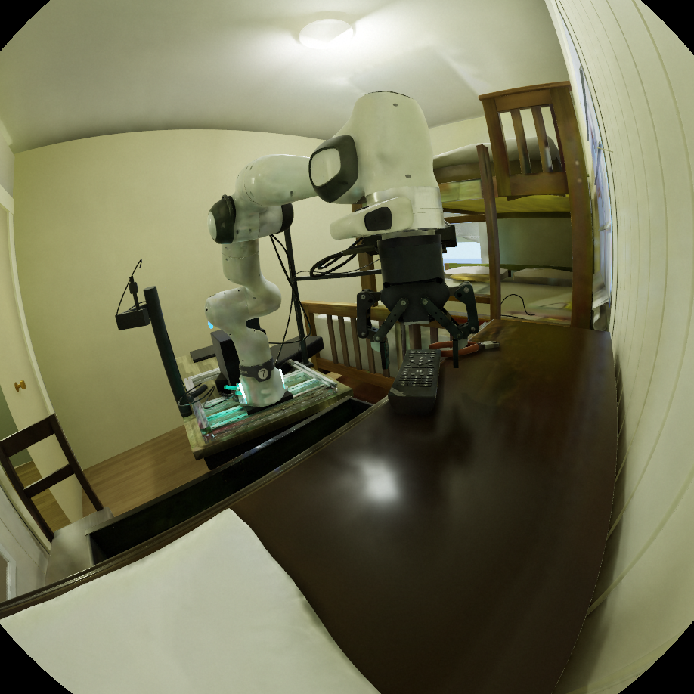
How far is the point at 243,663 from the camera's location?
10.0 centimetres

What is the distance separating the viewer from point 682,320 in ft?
0.395

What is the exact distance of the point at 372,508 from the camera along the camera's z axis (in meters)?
0.221

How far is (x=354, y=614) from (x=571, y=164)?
3.869 feet

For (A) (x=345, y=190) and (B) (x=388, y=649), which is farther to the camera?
(A) (x=345, y=190)

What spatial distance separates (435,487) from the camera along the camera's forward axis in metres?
0.231

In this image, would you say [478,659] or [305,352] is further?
[305,352]

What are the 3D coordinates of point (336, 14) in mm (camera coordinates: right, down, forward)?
(-48, -1661, 900)

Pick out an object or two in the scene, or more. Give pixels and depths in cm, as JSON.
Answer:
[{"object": "remote control", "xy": [406, 396], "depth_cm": 33.4}, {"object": "chair", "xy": [64, 542], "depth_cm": 65.7}]

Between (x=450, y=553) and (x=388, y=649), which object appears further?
(x=450, y=553)

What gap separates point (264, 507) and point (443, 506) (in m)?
0.146

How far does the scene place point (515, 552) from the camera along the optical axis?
0.502 ft

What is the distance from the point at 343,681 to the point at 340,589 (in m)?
0.065

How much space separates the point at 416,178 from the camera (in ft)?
0.932

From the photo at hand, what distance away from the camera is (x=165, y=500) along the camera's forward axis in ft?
1.947

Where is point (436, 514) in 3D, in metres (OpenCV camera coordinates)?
(0.067, 0.127, 0.203)

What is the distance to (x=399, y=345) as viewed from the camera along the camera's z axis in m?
1.503

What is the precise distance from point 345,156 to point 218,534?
396 mm
